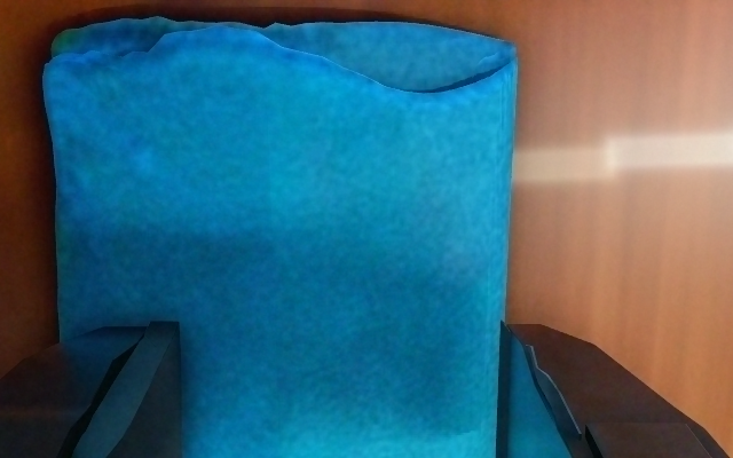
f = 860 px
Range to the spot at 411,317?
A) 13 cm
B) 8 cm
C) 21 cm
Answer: A
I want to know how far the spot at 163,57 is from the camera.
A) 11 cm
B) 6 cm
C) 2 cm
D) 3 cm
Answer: A
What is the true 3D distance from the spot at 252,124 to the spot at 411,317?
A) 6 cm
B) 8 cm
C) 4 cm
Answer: C
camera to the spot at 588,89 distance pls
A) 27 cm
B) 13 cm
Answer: B
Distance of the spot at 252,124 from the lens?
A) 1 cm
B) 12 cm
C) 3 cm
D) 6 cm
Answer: B
